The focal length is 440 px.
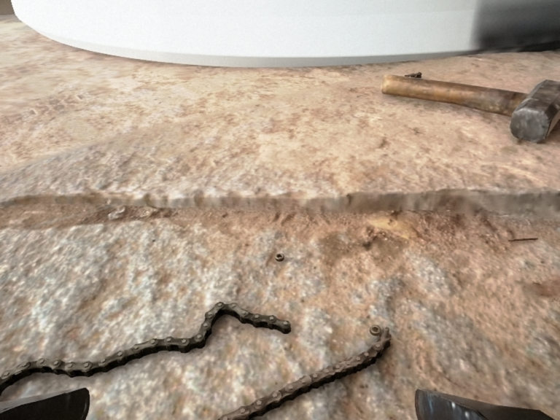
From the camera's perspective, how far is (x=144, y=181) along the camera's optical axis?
55.7cm

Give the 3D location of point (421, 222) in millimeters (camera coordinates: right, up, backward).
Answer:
(153, -14, -476)

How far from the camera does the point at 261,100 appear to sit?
71.2 centimetres

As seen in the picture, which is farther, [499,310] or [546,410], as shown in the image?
[499,310]

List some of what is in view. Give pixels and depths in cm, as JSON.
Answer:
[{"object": "dark metal bicycle chain", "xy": [148, 348], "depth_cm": 34.9}, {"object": "sledge hammer", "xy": [542, 99], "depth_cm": 53.2}]

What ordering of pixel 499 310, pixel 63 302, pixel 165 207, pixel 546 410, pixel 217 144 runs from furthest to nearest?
pixel 217 144, pixel 165 207, pixel 63 302, pixel 499 310, pixel 546 410

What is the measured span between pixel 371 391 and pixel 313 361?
4.7 centimetres

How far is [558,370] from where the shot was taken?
32.5 cm

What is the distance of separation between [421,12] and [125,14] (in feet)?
1.834

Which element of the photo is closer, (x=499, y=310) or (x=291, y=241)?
(x=499, y=310)

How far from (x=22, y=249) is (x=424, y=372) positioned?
0.424m

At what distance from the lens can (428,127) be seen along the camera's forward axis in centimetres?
58.5

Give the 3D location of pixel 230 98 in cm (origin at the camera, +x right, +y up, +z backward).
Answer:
(-8.2, 18.5, -73.1)

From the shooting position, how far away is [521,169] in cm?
49.4

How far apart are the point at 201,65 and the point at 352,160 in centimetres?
49.4

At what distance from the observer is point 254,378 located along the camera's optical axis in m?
0.324

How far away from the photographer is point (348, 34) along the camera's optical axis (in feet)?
2.541

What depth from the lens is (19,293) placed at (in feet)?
1.377
